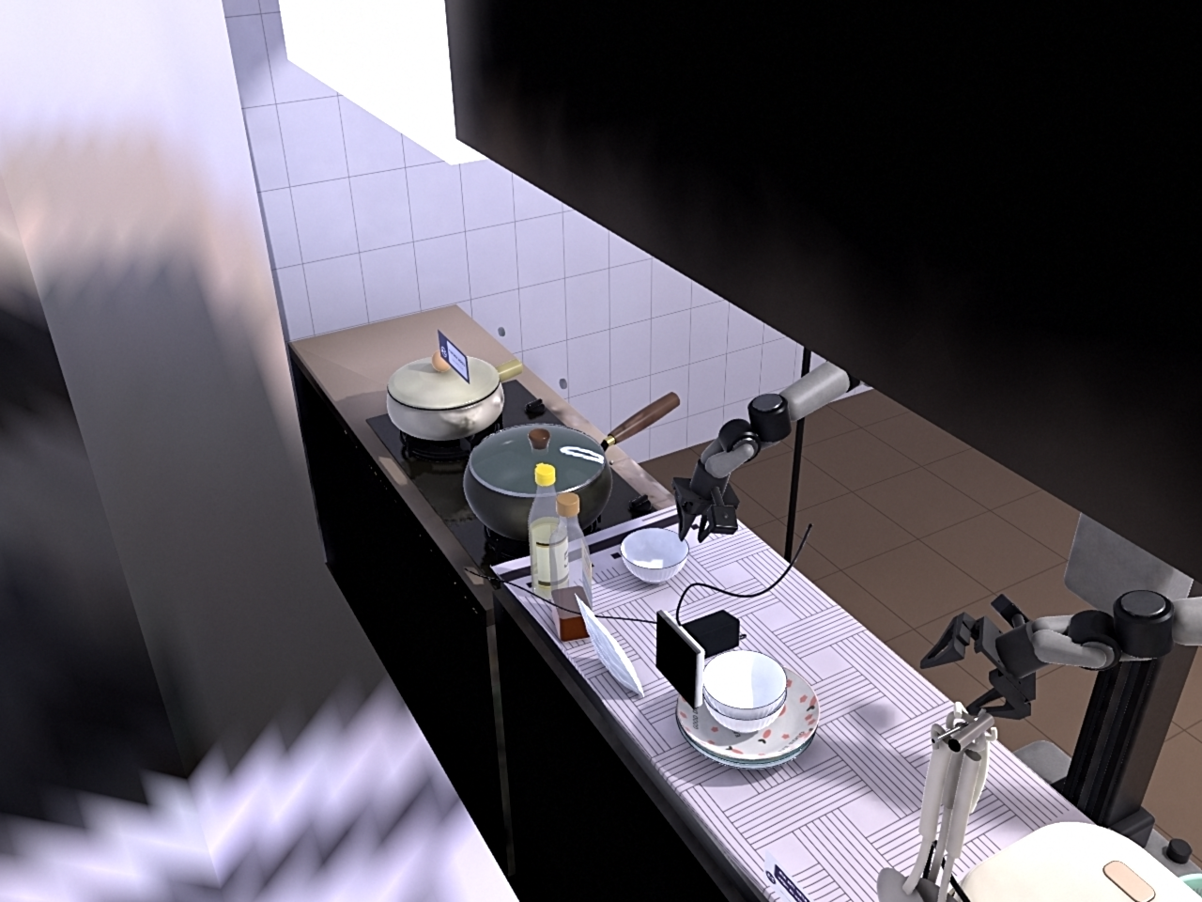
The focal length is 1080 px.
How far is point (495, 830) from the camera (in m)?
2.27
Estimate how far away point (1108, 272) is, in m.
0.61
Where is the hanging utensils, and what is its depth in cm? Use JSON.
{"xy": [960, 788], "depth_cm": 95.6}
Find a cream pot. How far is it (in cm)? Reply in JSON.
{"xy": [478, 420], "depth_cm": 225.8}
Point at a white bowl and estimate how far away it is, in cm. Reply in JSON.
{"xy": [653, 548], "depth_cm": 187.6}
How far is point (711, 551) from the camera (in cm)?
190.7
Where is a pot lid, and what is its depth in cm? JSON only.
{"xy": [575, 460], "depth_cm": 195.1}
